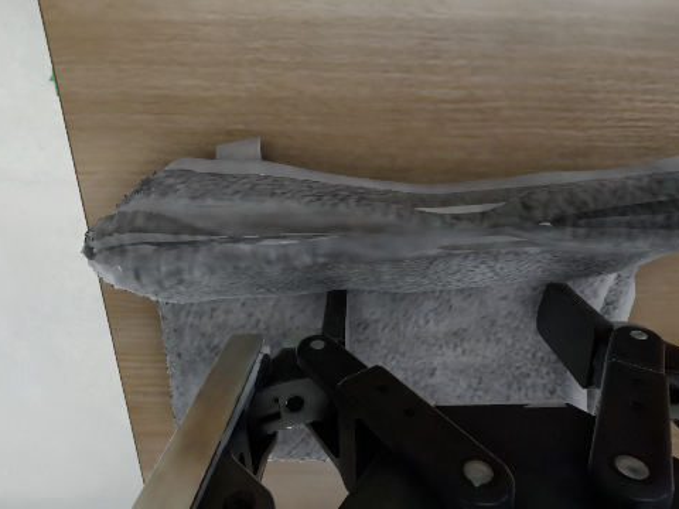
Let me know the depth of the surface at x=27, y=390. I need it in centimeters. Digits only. 108.0
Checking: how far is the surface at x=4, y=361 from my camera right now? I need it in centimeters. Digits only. 105.2
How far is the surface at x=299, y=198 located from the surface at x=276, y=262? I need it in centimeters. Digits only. 1.9
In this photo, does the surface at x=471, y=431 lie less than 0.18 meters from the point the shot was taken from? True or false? true
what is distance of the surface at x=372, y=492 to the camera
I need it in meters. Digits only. 0.078
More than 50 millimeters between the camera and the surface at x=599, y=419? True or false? true
